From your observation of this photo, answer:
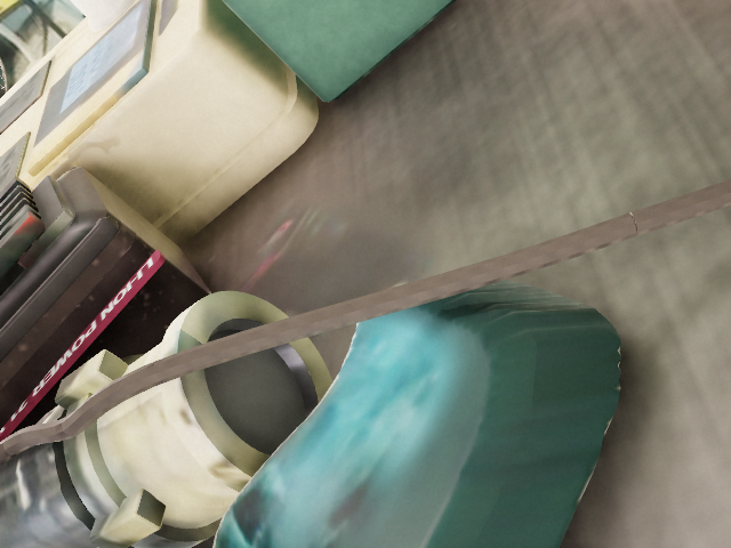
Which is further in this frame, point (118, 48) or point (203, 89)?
point (118, 48)

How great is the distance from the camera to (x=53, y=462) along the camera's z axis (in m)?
0.287

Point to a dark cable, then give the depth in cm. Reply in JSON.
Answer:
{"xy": [647, 223], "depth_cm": 24.1}

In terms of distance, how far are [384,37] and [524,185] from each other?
0.128m

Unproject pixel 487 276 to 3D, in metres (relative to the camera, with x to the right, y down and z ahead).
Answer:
(0.026, 0.001, 0.244)

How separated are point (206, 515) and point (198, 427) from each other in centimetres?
3.5

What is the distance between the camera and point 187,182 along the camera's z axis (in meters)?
0.436

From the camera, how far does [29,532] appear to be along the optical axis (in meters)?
0.293

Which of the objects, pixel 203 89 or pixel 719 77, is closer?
pixel 719 77

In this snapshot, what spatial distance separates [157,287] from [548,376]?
18.5 cm

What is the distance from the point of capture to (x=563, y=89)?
0.330 metres

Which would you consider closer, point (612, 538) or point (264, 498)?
point (612, 538)

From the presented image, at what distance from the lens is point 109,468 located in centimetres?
27.6

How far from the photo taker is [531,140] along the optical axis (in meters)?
0.325

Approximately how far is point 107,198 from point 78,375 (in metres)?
0.121

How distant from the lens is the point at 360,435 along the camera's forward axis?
9.25 inches

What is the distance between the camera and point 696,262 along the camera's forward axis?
250mm

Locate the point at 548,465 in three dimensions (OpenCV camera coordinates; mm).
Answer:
(33, 35, 211)
